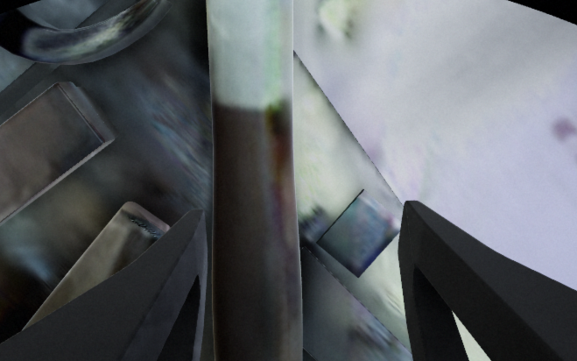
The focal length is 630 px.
Q: What is the direct line distance between the spot at pixel (313,301) and the steel scrap at pixel (362,230)? In inches, please.
A: ~1.2 inches
Q: How far is the steel scrap at pixel (362,230) from where the picture was taken? In inches, please.
A: ~8.5 inches
Q: What depth would a depth sensor at the camera report for the spot at pixel (208,247)? In inches, please.
A: ~8.6 inches
Q: Range to the spot at pixel (144,236)? In inches, please.
A: ~7.7 inches
Q: Tell me how far into the scene the spot at pixel (540,95) sits, measured from the camera. In inches, please.
A: ~8.2 inches
